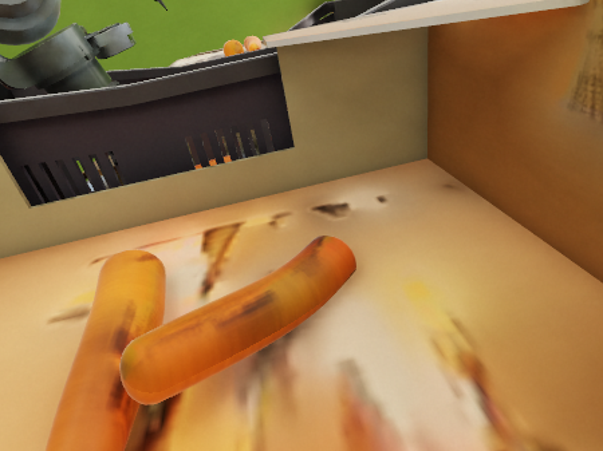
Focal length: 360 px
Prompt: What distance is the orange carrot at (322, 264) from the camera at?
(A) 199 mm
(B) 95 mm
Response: A

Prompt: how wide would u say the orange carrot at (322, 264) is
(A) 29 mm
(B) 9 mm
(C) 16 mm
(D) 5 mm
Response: A

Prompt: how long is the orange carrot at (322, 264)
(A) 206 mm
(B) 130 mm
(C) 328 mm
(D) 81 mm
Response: B

